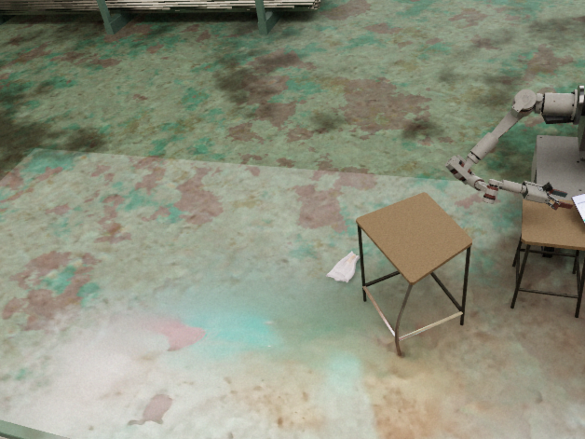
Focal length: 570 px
[request] How long would a straight line from the spot at (389,118) to the low stool at (556,235) be? In m, please. No need to be exact. Reply in plain English.
[reply] Somewhere around 1.8 metres.
[request] How long would a straight line from the white rag at (346,273) to the spot at (565,233) be? In m, please. No need to be exact. Reply in plain English.
[reply] Somewhere around 1.0 metres.
[request] How long would a straight line from the spot at (481,130) to the spot at (350,267) be? In m, please. No need to be exact. Reply in plain English.
[reply] Somewhere around 1.5 metres.
[request] How long would a straight line from the spot at (399,221) to the spot at (571,152) be? In m, please. No need to be exact. Reply in plain English.
[reply] Somewhere around 1.1 metres.
[request] What's the depth to the spot at (481,130)? In m, please. No need to be exact. Reply in plain English.
[reply] About 3.7 metres from the camera.
[request] I need to know which of the low stool at (556,235) and the white rag at (346,273) is farther from the camera. Reply in plain English.
[reply] The more distant is the white rag.
[request] Please tell me the depth of the spot at (362,125) as seen from the camera. In m, please. No need to be exact. Reply in plain English.
[reply] That's 3.9 metres.
[request] closest to cam between the spot at (399,221) and the spot at (389,118)? Reply in plain English.
[reply] the spot at (399,221)
